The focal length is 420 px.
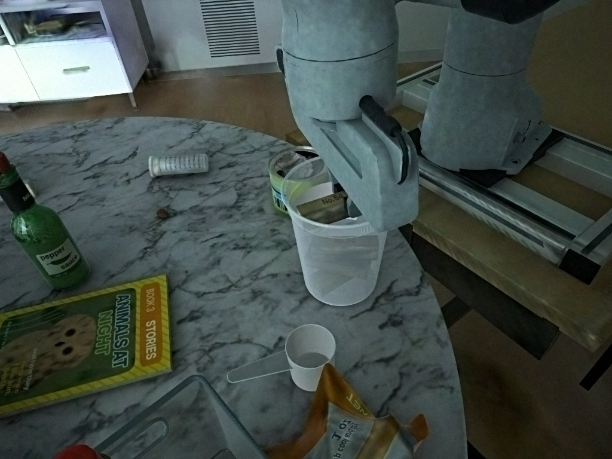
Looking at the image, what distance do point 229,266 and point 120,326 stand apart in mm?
139

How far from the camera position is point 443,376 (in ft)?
1.32

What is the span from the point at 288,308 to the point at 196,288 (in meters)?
0.12

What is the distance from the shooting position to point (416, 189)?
12.14 inches

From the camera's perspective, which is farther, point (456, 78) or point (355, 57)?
point (456, 78)

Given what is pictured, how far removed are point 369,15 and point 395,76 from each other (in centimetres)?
6.0

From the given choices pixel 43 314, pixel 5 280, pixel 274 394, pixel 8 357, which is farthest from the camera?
pixel 5 280

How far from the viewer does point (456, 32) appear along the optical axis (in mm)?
533

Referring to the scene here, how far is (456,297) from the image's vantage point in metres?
1.18

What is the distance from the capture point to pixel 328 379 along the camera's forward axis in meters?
0.35

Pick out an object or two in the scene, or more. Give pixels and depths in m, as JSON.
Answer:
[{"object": "green bottle", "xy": [69, 260], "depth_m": 0.489}, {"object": "book", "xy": [32, 375], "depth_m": 0.418}, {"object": "white tube", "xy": [194, 162], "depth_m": 0.657}, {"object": "small white cup", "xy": [314, 344], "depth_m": 0.422}]

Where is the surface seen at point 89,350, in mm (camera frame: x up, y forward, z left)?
(-126, 436, 226)

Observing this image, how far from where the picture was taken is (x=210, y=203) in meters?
0.62

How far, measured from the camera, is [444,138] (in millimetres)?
617

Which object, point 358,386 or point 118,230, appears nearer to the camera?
point 358,386

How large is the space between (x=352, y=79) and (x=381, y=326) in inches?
10.40

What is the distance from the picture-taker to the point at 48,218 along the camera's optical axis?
456 millimetres

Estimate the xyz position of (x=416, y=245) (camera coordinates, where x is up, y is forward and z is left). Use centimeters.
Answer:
(-2.4, 64.6, -17.0)
